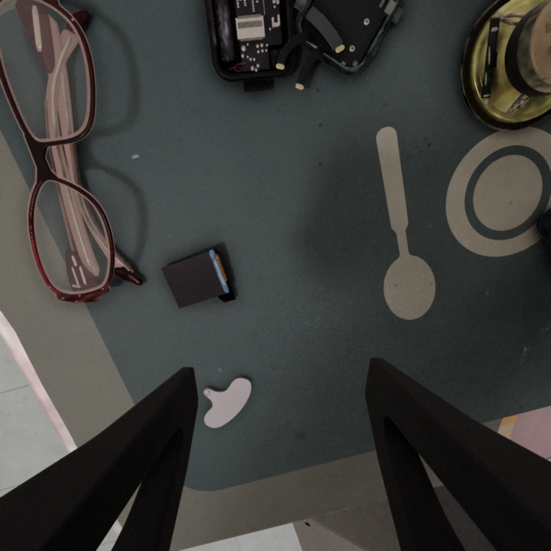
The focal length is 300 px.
1. Between the dark display module at (200, 274) and the red eyeglasses at (33, 48), what's the distance in centimeters?
11.6 centimeters
2. camera to the dark display module at (200, 274) distance pls
(Unit: centimeters)
16.4 centimeters
3. What's the camera's distance to the red eyeglasses at (33, 48) in centimeters?
12.3 centimeters
